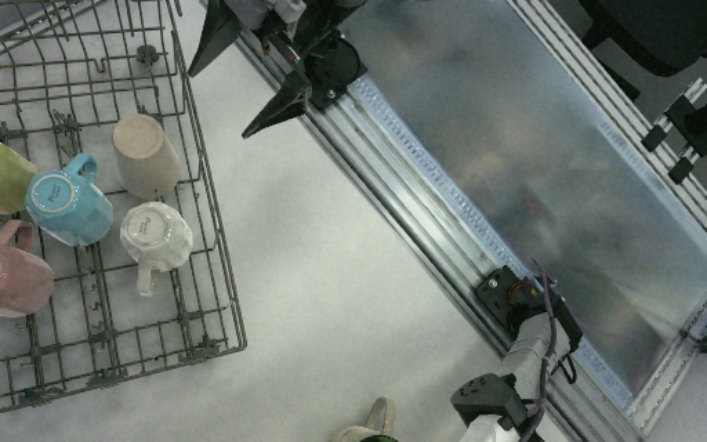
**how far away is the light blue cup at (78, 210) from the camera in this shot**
It's about 65.1 cm away.

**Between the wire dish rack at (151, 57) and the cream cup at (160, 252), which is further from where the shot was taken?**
I think the wire dish rack.

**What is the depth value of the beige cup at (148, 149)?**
I'd say 66.9 cm.

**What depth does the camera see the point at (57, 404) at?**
The point at (57, 404) sits about 72.7 cm away.

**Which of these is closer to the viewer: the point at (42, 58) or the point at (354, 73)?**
The point at (42, 58) is the nearer one.

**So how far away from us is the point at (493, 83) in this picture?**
108.2 cm or so.

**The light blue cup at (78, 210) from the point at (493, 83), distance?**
Around 79.1 cm, point to point.

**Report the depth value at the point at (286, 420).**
About 80.8 cm.

